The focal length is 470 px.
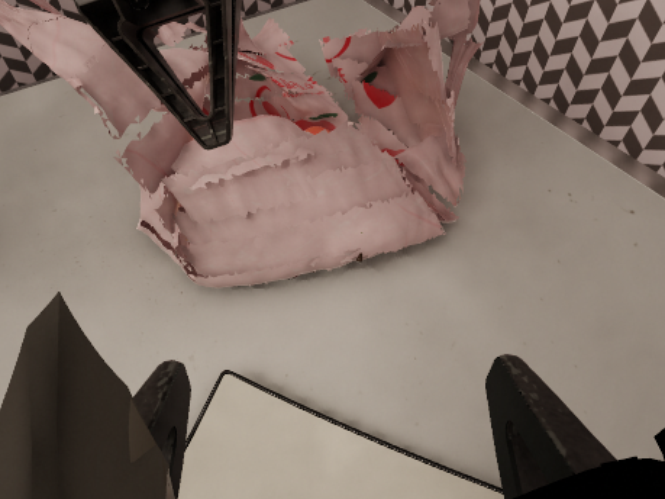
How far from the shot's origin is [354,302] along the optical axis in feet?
1.383

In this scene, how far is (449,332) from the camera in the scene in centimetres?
40.4

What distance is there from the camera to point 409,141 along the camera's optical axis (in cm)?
54.6

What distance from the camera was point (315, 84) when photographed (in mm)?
550

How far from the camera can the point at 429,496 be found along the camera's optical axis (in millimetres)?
310

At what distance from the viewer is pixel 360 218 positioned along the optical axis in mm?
405

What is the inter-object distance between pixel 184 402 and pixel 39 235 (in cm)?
44.8

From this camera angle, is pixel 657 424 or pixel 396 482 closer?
pixel 396 482

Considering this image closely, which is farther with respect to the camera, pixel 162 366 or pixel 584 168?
pixel 584 168

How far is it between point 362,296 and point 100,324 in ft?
0.766

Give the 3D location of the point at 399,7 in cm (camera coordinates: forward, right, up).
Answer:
(77.2, 10.8, 39.6)

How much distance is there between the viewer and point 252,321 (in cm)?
41.0

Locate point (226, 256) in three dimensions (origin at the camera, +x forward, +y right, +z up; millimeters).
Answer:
(396, -90, -5)

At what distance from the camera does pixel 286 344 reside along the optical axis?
1.300 ft

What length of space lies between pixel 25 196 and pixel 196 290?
0.800 ft

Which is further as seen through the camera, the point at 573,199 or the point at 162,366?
the point at 573,199

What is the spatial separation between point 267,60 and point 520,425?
20.68 inches
